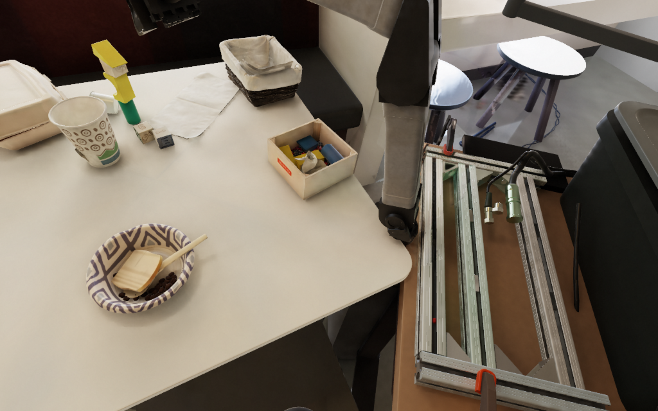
Euclidean the patterned paper cup located at (x=101, y=151)–the yellow arch block located at (x=121, y=81)	0.151m
spatial distance the white folded napkin located at (x=182, y=121) to the wooden box located at (x=290, y=137)	0.266m
depth to the wooden box located at (x=290, y=137)	0.713m
camera range to the white folded napkin located at (x=182, y=121)	0.771m
range to the patterned paper cup located at (x=101, y=151)	0.633m
range to the lined basket located at (x=279, y=87)	0.819m
